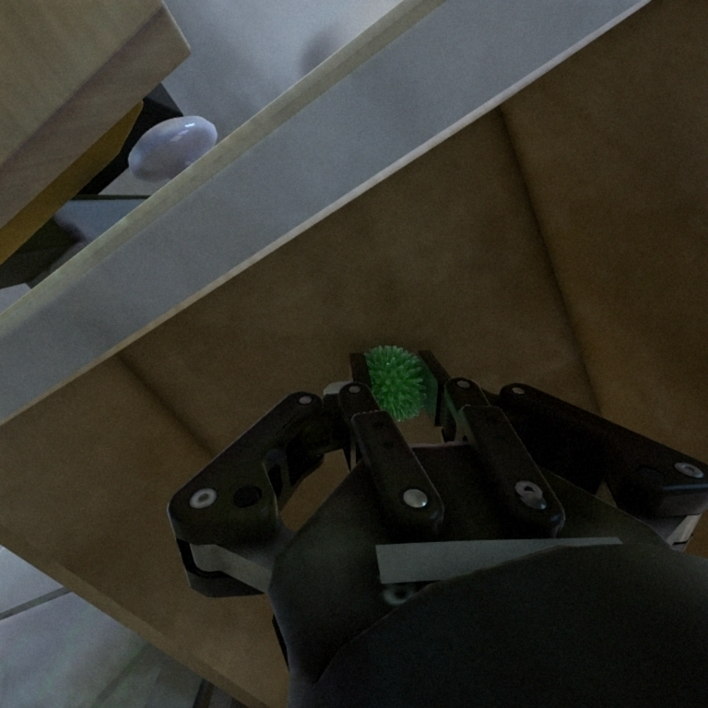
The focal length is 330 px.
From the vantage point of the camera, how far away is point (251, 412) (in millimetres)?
217

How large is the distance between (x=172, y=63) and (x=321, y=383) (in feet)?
0.532

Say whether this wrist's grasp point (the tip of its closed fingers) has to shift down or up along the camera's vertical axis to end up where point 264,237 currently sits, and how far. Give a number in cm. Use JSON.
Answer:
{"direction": "up", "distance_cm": 2.8}

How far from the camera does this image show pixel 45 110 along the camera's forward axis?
0.122 metres

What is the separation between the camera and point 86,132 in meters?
0.139

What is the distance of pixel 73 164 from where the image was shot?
178 millimetres

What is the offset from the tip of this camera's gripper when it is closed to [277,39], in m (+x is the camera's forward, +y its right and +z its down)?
(0.541, -0.181, -0.684)

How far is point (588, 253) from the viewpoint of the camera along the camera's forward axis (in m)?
0.135

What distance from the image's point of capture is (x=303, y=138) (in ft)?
0.167

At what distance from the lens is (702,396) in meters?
0.113

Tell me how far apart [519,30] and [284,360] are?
0.175 metres

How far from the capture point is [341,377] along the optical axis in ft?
0.669

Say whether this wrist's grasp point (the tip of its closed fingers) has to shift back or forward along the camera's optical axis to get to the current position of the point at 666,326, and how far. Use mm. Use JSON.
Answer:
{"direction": "back", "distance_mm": 58}

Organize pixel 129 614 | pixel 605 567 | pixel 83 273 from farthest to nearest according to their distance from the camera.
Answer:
pixel 129 614 > pixel 83 273 > pixel 605 567

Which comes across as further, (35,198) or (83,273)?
(35,198)

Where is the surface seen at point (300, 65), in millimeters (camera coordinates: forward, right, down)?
(729, -117, -634)

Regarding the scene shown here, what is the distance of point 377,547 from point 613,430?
8.3 centimetres

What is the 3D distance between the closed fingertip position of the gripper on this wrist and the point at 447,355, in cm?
4.6

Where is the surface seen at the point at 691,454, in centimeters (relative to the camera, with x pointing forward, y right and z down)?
(13.6, 13.9, 4.1)

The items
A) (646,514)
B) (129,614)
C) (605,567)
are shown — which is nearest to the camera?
(605,567)

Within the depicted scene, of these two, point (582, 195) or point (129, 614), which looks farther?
point (129, 614)

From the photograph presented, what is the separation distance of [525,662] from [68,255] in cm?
48.6

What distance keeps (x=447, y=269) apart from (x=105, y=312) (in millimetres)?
152

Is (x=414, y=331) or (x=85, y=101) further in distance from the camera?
(x=414, y=331)

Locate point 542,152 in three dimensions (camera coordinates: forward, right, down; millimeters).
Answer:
(131, 75, -80)

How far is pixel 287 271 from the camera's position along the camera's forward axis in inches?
6.97

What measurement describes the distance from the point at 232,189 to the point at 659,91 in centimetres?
9.8
